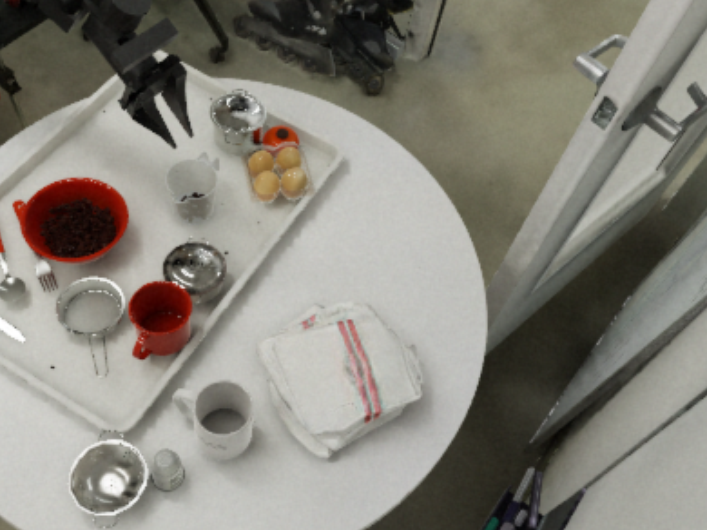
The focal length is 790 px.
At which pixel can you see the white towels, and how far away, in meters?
[319, 314], 1.204 meters

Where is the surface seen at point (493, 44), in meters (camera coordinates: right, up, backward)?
(0.494, 0.775, -2.774)

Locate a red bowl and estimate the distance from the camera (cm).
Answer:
(49, 200), 126.9 cm

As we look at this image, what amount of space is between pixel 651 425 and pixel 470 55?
1883 mm

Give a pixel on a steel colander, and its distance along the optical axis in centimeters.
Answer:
(129,492), 106.9 centimeters

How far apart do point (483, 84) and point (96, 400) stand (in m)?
1.897

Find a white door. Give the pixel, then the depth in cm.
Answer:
(671,29), 107.3 cm

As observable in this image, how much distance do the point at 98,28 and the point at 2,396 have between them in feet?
1.764

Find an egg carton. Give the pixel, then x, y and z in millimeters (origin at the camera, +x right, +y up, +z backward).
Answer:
[276,167], at (-129, 163, -1322)

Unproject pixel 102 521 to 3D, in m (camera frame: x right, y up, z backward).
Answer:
(-0.335, -0.342, -1.056)

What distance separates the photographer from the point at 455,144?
2494mm

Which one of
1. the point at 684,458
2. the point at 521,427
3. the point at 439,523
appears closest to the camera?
the point at 684,458

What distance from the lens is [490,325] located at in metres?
1.792

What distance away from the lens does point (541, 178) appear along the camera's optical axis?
2466 millimetres

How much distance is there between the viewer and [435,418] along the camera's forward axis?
3.943ft

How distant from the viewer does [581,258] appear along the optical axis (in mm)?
2071

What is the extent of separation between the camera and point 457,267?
1.357 metres

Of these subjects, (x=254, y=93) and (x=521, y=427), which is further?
(x=521, y=427)

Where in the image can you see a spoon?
(9, 287)

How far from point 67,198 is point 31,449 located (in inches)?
16.21

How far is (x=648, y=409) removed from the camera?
1.194m

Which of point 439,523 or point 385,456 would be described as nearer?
point 385,456

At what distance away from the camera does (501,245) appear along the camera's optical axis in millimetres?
2304
